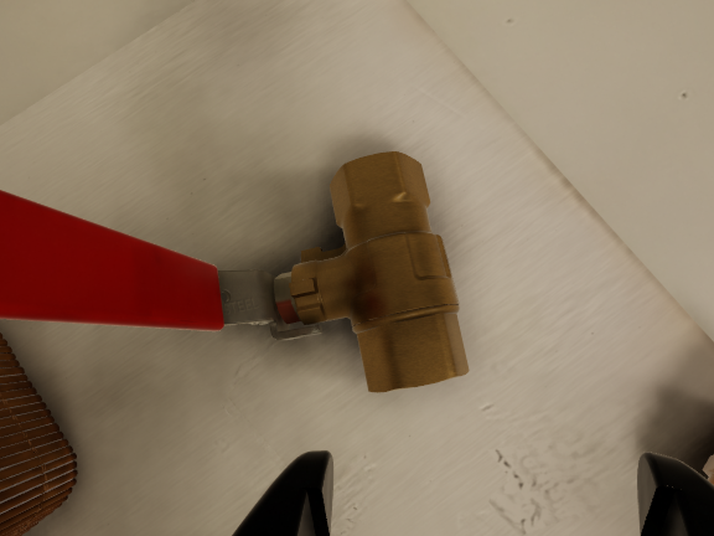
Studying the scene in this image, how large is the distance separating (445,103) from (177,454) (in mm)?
141

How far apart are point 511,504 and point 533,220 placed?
86mm

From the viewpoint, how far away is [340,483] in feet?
0.406

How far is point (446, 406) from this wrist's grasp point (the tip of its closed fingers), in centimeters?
6.2

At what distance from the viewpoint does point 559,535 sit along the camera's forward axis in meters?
0.118

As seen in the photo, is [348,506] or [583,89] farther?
[583,89]

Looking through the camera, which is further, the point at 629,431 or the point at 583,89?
the point at 583,89

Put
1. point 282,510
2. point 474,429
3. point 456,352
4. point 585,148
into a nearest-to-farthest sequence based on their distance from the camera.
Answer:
point 282,510 → point 456,352 → point 474,429 → point 585,148

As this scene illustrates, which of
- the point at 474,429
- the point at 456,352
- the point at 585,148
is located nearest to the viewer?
the point at 456,352

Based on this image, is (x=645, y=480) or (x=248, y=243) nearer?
(x=645, y=480)

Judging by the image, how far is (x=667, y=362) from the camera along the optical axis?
0.404ft

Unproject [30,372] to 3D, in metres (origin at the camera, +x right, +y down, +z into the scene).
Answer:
(-0.102, 0.033, 0.134)

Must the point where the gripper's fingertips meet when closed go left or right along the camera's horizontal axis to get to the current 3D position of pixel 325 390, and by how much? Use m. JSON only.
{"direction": "left", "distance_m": 0.022}

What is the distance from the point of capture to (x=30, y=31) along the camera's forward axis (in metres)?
0.165

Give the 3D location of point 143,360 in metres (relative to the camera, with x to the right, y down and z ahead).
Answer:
(-0.067, 0.029, 0.133)

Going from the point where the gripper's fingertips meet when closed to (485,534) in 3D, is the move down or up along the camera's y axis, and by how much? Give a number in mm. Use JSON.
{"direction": "down", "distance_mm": 48}

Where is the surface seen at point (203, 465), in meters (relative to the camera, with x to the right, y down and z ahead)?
(-0.046, 0.059, 0.127)

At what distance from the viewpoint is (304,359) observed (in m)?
0.130

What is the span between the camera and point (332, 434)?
0.126m

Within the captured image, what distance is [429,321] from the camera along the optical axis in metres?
0.100

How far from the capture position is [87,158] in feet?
0.474

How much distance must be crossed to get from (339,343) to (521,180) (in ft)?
0.260

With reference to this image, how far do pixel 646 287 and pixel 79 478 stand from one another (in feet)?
0.601

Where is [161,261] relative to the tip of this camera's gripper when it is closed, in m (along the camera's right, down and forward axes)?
(-0.050, -0.031, 0.016)

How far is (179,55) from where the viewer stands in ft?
0.486

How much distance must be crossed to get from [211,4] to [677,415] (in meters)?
0.205

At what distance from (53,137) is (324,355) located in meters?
0.119
